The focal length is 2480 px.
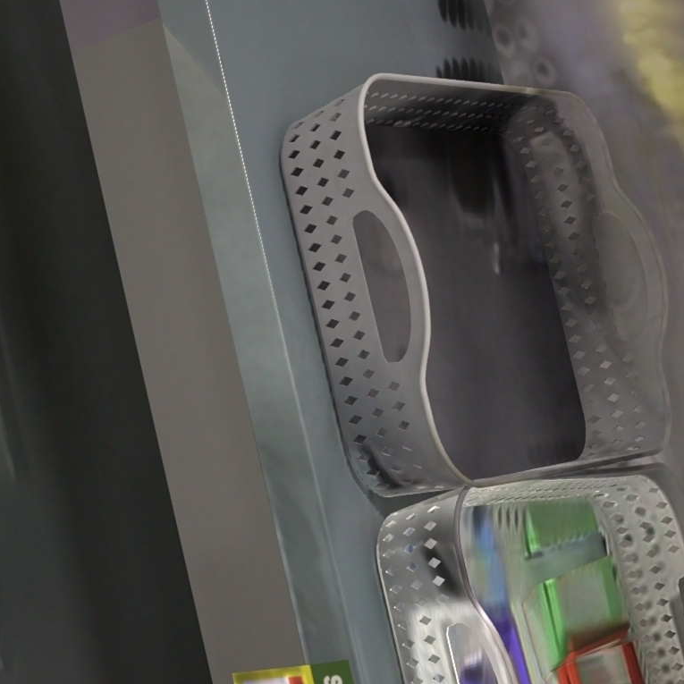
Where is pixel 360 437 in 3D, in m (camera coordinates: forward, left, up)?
(1.541, -0.012, -0.060)

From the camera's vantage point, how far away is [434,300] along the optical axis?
166.0cm

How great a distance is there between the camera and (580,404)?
179.7 centimetres

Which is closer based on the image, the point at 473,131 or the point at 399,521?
the point at 399,521

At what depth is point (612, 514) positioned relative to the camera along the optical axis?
1782mm

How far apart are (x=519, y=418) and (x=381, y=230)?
0.184 m

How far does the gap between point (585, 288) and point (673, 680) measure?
0.947 feet

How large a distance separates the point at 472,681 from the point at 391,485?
137mm

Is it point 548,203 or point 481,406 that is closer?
point 481,406

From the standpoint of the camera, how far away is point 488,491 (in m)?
1.581

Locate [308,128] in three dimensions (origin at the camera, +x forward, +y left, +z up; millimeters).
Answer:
(1540, 21, 133)

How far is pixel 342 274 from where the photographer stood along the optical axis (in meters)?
1.521

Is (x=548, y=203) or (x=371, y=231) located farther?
(x=548, y=203)

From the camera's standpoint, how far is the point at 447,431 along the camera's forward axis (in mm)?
1632

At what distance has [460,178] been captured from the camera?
1.733 metres

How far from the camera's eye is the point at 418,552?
150.7cm

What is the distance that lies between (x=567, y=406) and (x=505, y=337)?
8.6 cm
